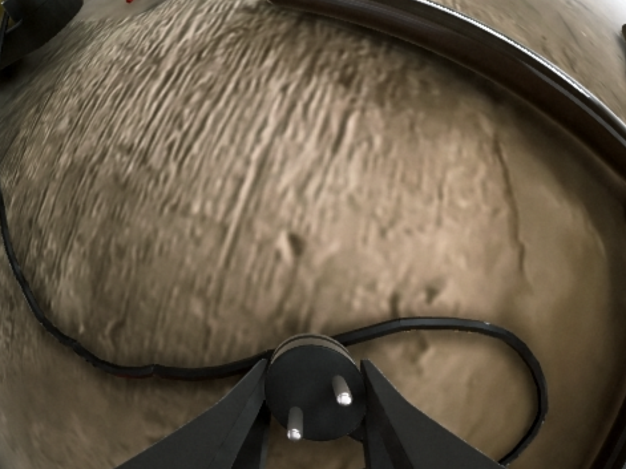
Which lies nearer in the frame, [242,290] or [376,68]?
[242,290]

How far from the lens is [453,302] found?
12.0 cm

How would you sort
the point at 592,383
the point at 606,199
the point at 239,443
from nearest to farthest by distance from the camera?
the point at 239,443 < the point at 592,383 < the point at 606,199

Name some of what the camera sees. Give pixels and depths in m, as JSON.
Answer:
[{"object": "black power plug", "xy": [316, 397], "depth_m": 0.080}, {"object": "power cord", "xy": [250, 364], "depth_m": 0.110}]

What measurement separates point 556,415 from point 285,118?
217 millimetres

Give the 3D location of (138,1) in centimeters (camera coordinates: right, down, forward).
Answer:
(-15.7, -21.6, 18.2)

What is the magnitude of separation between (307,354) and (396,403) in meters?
0.030

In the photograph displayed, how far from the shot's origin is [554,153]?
13.7 centimetres

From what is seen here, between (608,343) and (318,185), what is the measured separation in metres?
0.200

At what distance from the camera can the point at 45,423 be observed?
10.6 cm

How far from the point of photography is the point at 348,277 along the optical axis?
0.123 m

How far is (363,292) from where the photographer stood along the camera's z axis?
0.122 metres

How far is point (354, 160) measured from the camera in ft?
0.444

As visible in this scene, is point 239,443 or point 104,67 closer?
point 239,443

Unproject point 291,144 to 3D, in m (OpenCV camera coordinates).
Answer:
(-0.010, -0.043, 0.138)

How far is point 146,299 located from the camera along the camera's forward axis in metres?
0.123

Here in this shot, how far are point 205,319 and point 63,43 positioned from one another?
0.314m

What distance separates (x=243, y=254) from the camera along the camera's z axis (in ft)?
0.415
